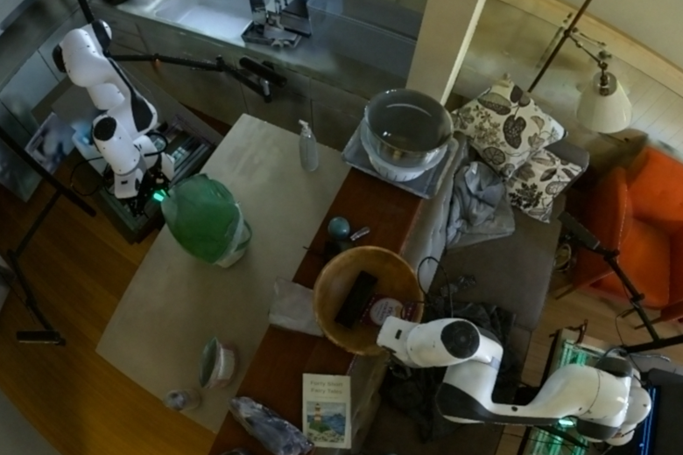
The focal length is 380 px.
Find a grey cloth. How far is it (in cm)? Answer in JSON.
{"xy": [468, 220], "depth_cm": 180.1}
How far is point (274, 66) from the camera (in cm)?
166.4
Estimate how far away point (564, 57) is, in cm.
168.9
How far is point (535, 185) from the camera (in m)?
1.84
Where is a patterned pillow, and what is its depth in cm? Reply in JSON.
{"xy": [528, 187], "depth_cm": 186.0}
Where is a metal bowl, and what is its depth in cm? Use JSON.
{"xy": [408, 143], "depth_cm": 122.8}
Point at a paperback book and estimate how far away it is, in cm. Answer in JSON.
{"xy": [327, 416], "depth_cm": 85.1}
